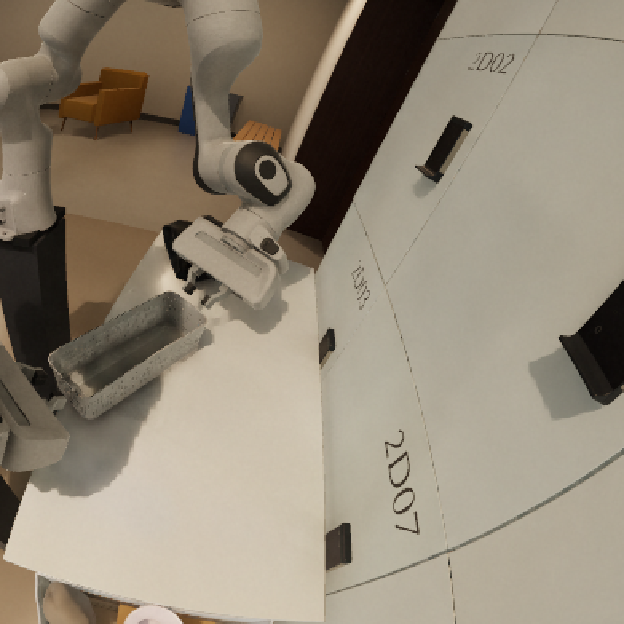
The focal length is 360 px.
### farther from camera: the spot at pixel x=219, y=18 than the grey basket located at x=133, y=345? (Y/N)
N.

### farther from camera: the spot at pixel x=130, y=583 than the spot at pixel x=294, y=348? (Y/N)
N.

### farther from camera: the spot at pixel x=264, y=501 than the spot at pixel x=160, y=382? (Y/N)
N.

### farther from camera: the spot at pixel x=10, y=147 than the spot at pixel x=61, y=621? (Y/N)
Y.

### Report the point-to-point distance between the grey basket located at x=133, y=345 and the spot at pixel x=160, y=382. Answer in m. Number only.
0.084

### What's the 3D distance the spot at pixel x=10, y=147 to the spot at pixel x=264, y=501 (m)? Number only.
0.798

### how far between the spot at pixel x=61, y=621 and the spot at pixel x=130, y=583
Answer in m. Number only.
0.177

